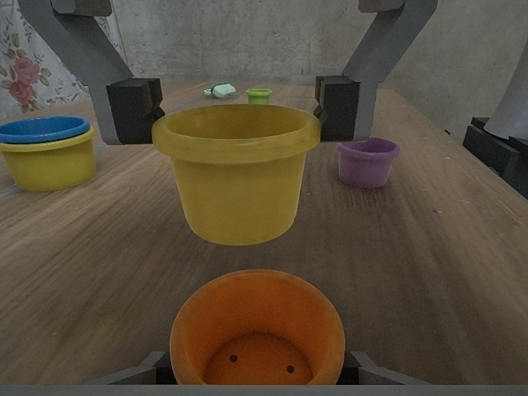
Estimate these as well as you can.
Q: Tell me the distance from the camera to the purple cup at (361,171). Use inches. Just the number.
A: 11.7
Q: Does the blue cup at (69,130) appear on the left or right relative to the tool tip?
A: left
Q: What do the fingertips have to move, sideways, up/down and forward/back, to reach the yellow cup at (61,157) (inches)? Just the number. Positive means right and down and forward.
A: -6.9, -4.7, +6.0
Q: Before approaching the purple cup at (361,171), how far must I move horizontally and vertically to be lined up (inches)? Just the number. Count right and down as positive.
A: +3.6, -4.3
